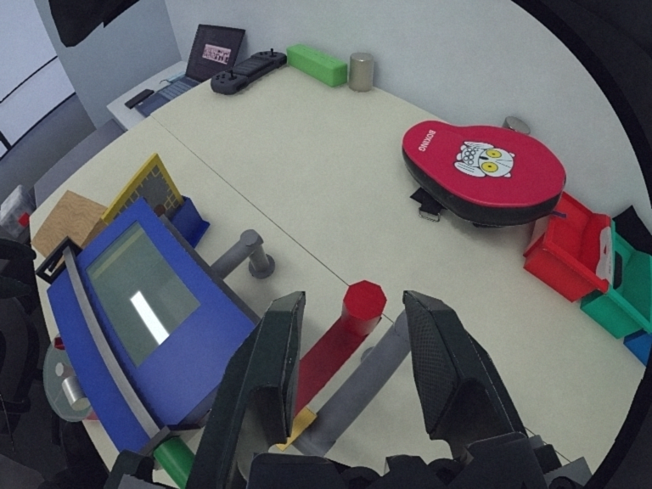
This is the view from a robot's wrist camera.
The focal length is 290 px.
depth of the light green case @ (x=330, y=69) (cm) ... 54.2
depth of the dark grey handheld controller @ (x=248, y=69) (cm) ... 60.2
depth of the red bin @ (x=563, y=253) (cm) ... 27.7
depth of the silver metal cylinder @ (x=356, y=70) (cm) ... 52.8
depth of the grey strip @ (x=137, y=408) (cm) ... 10.5
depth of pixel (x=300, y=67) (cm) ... 62.4
